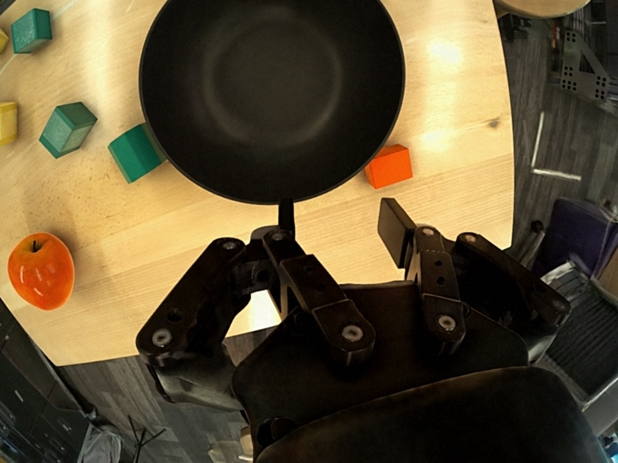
[INFO] larger camera distance the orange block at pixel (389, 164) or the point at (224, 354): orange block at pixel (389, 164)
[INFO] larger camera distance the point at (468, 320) or the red apple at pixel (52, 283): red apple at pixel (52, 283)
[INFO] larger camera distance the green cube at pixel (78, 117) or the point at (372, 312): green cube at pixel (78, 117)
